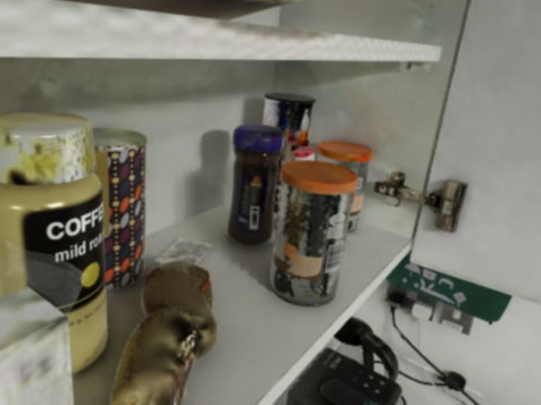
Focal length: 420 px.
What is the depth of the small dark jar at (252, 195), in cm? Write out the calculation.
True size ≈ 5.4 cm
Edge pixels: (232, 194), (274, 198)
Size in the image = sqrt((274 - 232)^2 + (198 - 194)^2) = 42 px
Depth = focal length * true size / size in the image = 420 * 5.4 / 42 = 54.0 cm
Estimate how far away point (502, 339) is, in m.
1.155
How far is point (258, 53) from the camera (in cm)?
22.6
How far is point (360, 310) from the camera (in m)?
1.405
